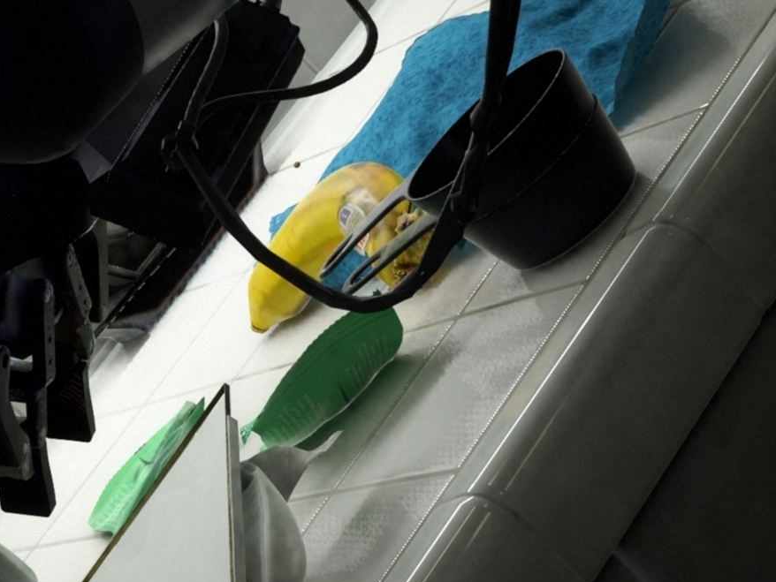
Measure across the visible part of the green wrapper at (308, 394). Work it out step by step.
Actual size ~ 8.8 cm
Edges: (262, 441), (394, 309)
Size in the image = sqrt((394 - 262)**2 + (441 - 309)**2) = 187 px
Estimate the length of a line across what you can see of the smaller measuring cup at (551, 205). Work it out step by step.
Actual size ~ 7.8 cm
Edges: (501, 260), (618, 134)
Size in the image = sqrt((618 - 501)**2 + (260 - 134)**2) = 172 px
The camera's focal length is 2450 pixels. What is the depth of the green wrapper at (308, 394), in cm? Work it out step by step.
Depth = focal length * actual size / size in the image = 2450 * 8.8 / 187 = 115.3 cm
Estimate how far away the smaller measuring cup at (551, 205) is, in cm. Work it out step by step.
Depth = focal length * actual size / size in the image = 2450 * 7.8 / 172 = 111.1 cm
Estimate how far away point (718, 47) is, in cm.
116.5
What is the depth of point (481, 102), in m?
0.67
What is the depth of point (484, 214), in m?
1.10
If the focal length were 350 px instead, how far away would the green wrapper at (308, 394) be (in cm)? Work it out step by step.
Depth = focal length * actual size / size in the image = 350 * 8.8 / 187 = 16.5 cm
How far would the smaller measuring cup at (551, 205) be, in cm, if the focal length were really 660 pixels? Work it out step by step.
Depth = focal length * actual size / size in the image = 660 * 7.8 / 172 = 29.9 cm
